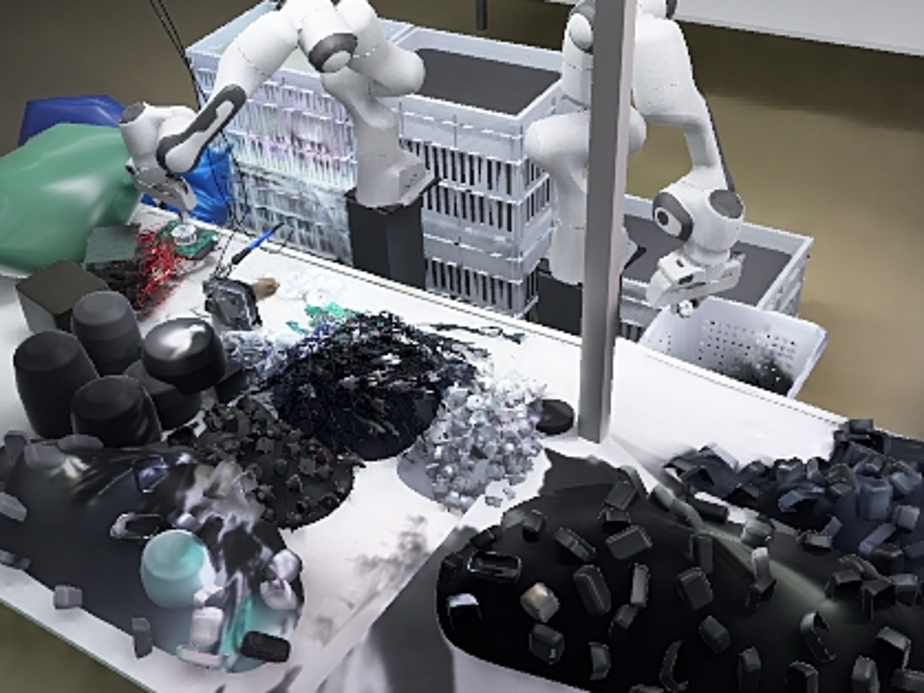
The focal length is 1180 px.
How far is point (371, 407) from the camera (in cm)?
232.1
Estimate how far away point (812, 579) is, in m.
1.879
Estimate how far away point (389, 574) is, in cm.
211.6
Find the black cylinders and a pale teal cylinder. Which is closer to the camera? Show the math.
Black cylinders: pixel (60, 391), depth ≈ 243.4 cm
Pale teal cylinder: pixel (168, 555), depth ≈ 207.8 cm
Compare the depths: 207.8 < 243.4
Closer to the camera: pale teal cylinder
